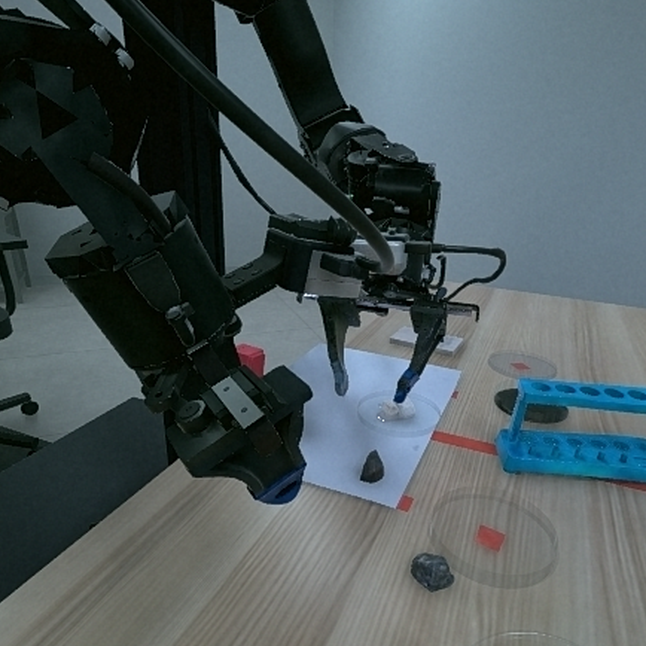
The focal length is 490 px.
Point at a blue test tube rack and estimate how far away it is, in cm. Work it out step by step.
Location: (603, 460)
Edges: (592, 476), (600, 384)
Apparent size = sqrt((600 - 592)**2 + (476 - 384)**2) = 92 px
Actual size ~ 8.7 cm
Depth = focal length * actual size / apparent size = 490 * 8.7 / 92 = 46.3 cm
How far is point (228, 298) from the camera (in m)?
0.23
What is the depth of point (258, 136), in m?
0.12
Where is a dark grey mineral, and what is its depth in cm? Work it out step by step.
Location: (436, 572)
Edges: (415, 578), (447, 564)
Apparent size = sqrt((447 - 415)**2 + (578 - 564)**2) = 35 px
Actual size ~ 2.5 cm
Depth = focal length * actual size / apparent size = 490 * 2.5 / 35 = 35.0 cm
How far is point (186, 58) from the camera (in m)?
0.11
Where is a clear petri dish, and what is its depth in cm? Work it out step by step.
Location: (502, 551)
Edges: (431, 512), (557, 563)
Apparent size = sqrt((557 - 431)**2 + (563 - 512)**2) = 136 px
Actual size ~ 9.8 cm
Depth = focal length * actual size / apparent size = 490 * 9.8 / 136 = 35.3 cm
